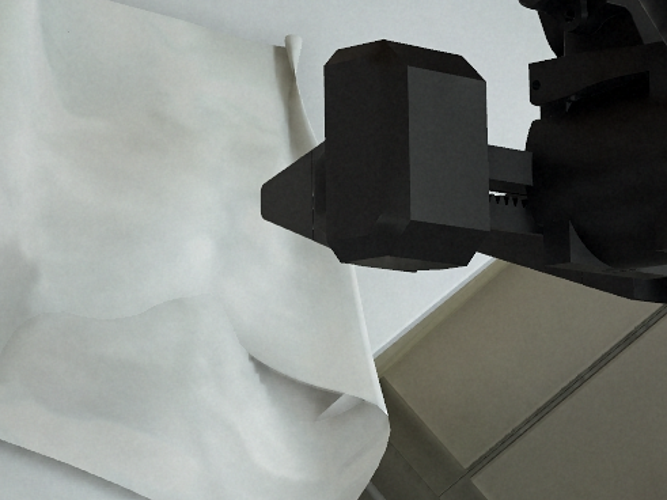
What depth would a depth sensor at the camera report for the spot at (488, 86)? About 1237 mm.
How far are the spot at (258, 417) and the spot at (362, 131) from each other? About 234 mm.
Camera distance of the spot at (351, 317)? About 1033 mm.
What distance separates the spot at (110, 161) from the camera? About 1025 mm.
